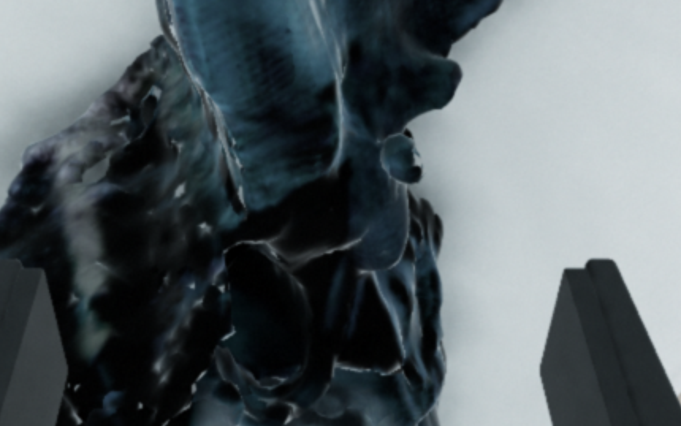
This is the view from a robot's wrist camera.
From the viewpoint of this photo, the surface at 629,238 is 276mm away.
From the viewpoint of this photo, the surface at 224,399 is 185mm away.
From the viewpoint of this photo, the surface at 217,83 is 169mm away.
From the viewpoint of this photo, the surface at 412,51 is 210mm away.
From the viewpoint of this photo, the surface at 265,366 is 220mm away.
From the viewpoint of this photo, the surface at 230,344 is 222mm away.
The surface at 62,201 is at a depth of 216mm.
